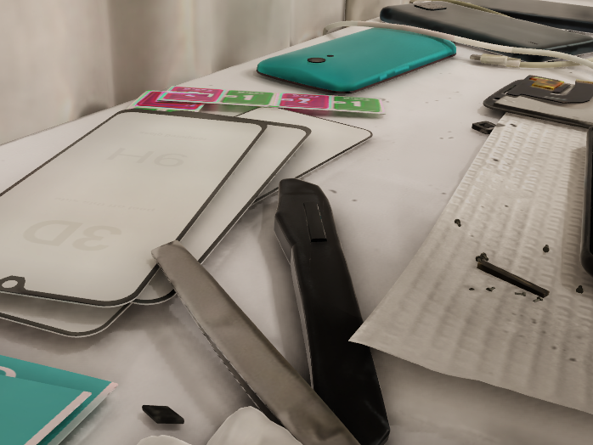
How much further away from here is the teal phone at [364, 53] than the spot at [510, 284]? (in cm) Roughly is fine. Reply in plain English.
22 cm more distance.
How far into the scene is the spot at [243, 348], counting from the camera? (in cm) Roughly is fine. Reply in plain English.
Its depth is about 16 cm.
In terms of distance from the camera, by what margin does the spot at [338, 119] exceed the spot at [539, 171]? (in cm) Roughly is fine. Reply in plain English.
Something like 6 cm.
